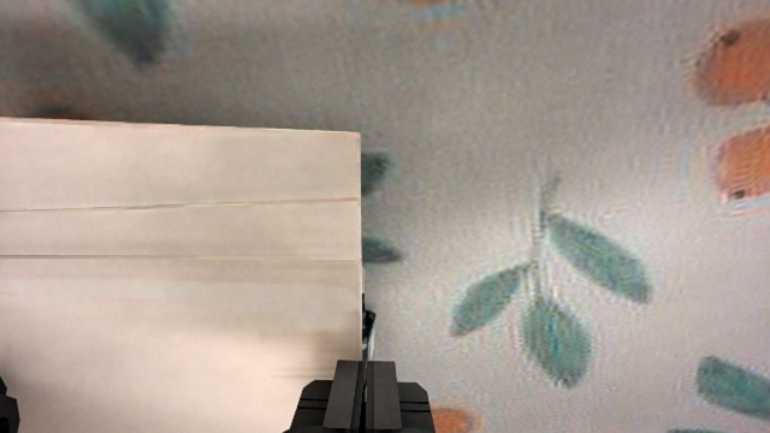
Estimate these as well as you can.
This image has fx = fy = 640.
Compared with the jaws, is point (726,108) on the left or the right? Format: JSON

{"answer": "right"}

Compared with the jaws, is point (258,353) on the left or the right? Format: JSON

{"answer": "left"}

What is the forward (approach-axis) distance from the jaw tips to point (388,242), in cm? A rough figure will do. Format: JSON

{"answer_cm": 4}

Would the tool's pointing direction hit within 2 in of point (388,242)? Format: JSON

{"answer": true}

